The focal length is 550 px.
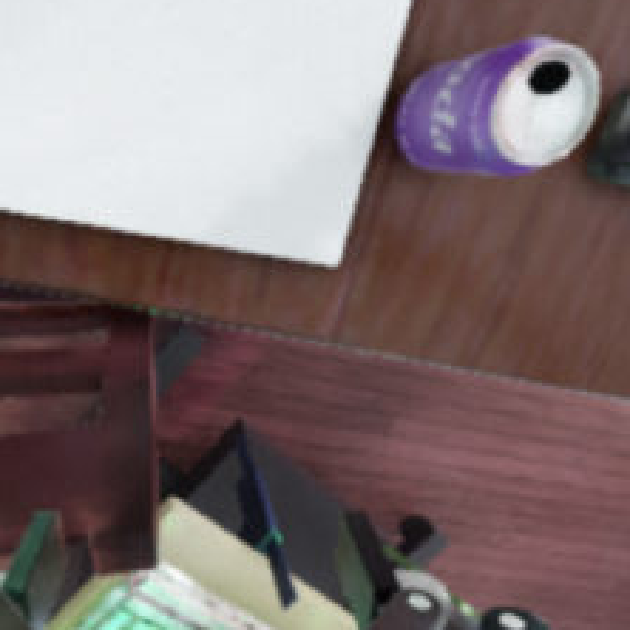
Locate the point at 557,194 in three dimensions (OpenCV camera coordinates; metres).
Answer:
(0.173, -0.082, 0.494)

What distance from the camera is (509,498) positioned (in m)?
1.596

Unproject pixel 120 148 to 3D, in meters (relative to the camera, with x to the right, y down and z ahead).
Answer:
(-0.138, -0.109, 0.380)

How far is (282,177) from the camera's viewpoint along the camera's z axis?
418 millimetres

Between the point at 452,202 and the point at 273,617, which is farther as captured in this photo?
the point at 273,617

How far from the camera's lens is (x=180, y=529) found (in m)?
0.467

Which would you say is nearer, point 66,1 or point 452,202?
point 66,1

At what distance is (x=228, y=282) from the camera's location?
0.434 m

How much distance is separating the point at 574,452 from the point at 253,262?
1.439 m

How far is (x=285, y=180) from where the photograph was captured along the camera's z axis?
41.9cm

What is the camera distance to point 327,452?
139.4 centimetres

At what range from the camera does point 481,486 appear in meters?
1.558

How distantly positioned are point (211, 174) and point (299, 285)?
0.108 meters

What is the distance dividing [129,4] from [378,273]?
253mm

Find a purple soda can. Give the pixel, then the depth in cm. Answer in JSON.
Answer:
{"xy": [515, 117], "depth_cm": 33.6}

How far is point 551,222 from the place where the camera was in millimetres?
500

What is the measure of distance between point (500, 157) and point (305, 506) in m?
0.958
